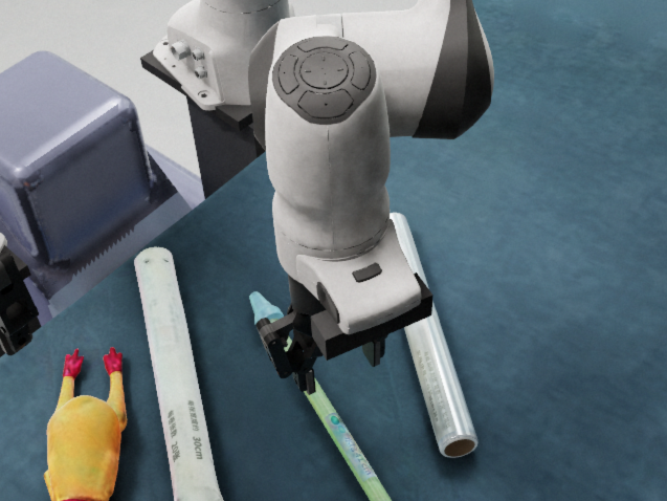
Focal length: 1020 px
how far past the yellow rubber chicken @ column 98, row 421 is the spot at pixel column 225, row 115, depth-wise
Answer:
14.2 inches
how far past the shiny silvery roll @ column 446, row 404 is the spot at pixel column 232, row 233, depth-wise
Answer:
8.3 inches
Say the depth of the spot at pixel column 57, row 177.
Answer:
50.8 inches
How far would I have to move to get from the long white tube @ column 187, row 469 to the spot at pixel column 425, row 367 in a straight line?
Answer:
10.1 inches
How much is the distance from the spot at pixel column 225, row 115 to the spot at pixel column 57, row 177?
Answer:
9.1 inches
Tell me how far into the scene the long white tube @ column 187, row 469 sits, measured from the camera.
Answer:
38.0 inches
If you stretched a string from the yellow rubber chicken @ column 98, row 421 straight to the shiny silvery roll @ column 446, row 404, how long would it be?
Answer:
13.2 inches
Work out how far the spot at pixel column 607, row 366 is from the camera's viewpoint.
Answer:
42.2 inches
